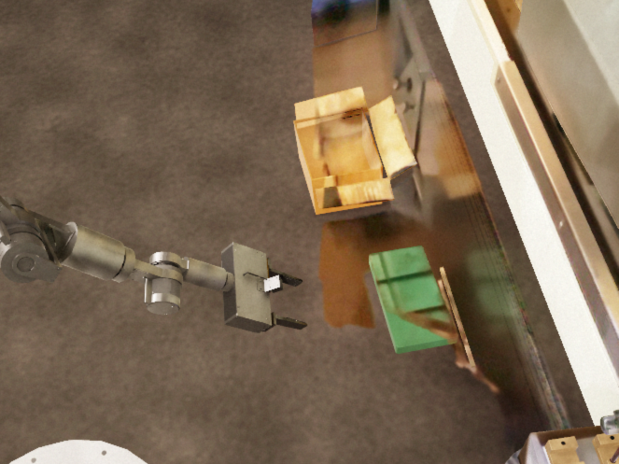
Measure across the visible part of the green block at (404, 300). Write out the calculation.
True span ≈ 14.6 cm
Edges: (381, 307), (439, 290)
Span in pixels = sqrt((439 - 381)^2 + (307 - 290)^2) = 60 px
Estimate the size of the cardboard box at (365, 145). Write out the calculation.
True span ≈ 31.5 cm
Edges: (300, 163), (405, 135)
Span in pixels = sqrt((405 - 300)^2 + (163 - 135)^2) = 109 px
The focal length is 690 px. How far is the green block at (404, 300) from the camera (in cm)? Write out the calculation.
Depth = focal length * true span / span in pixels = 690 * 14.6 / 60 = 167.9 cm
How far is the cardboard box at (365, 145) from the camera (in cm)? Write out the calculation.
Depth = focal length * true span / span in pixels = 690 * 31.5 / 109 = 199.4 cm
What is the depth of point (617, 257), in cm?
101.0
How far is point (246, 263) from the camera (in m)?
1.367
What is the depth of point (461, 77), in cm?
138.6
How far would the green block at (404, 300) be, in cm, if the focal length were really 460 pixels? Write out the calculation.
Depth = focal length * true span / span in pixels = 460 * 14.6 / 60 = 111.9 cm
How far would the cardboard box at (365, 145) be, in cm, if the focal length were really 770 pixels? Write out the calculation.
Depth = focal length * true span / span in pixels = 770 * 31.5 / 109 = 222.5 cm
